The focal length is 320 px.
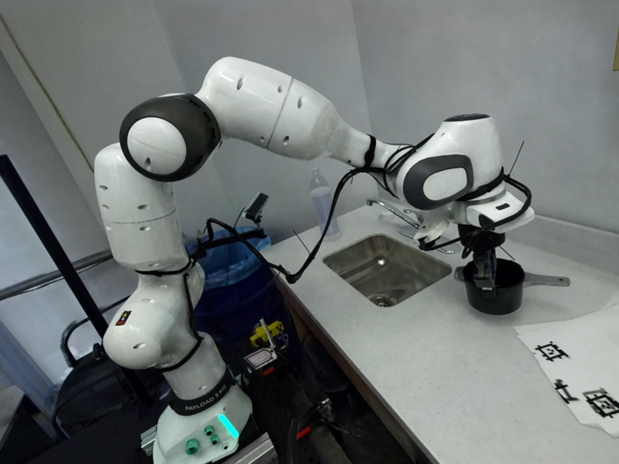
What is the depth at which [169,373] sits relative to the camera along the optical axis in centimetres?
60.0

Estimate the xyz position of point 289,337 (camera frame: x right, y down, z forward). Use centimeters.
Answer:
(-10.0, 54.1, 164.1)

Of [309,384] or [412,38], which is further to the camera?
[309,384]

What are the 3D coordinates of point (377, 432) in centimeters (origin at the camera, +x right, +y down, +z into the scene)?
(30.1, 88.3, 141.1)

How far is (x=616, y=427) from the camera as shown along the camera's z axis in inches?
18.88

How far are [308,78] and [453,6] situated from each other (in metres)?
0.64

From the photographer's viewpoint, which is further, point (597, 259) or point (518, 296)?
point (597, 259)

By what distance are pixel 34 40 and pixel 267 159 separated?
1.04m

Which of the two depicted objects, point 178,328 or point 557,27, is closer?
point 178,328

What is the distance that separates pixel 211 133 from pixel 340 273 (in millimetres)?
892

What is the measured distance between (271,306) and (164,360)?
94.7 centimetres

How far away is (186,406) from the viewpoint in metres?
0.64

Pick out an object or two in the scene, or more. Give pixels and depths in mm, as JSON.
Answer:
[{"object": "chrome tap spout", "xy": [414, 223], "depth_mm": 1077}]

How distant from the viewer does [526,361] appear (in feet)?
2.00

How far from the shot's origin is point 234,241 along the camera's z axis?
47.23 inches

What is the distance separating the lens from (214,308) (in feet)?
4.42

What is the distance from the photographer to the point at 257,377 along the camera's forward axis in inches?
35.43

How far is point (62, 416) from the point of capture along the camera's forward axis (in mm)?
1258
